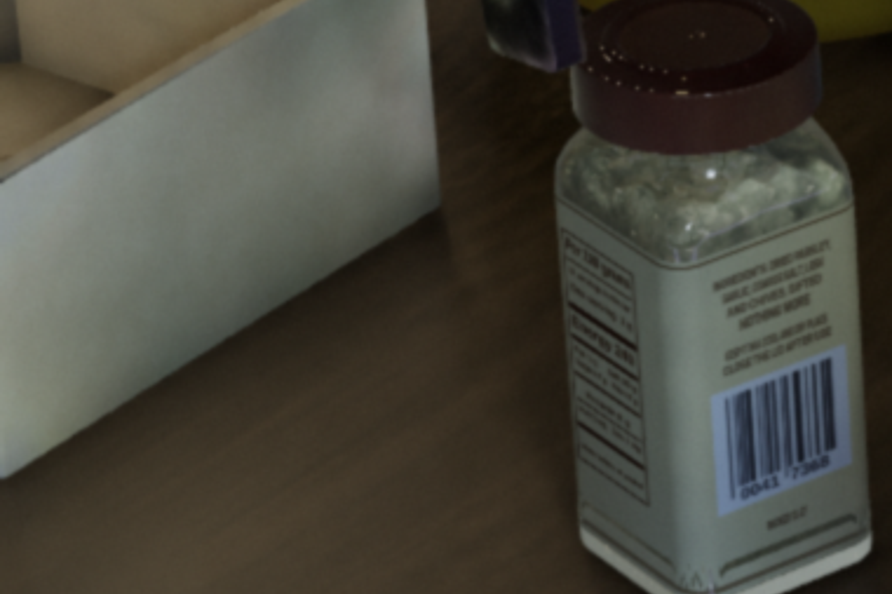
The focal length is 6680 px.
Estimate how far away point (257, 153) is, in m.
1.311
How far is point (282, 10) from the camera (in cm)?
130.8
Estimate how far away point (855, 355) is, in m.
1.215
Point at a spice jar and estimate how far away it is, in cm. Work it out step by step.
Pixel: (710, 510)
Opposite edges: (568, 378), (861, 362)
Size in the image = √((861 - 568)² + (378 - 362)²) = 293 px
True size ≈ 5.4 cm
Depth = focal length × true size / size in the image = 6680 × 5.4 / 293 = 123.1 cm
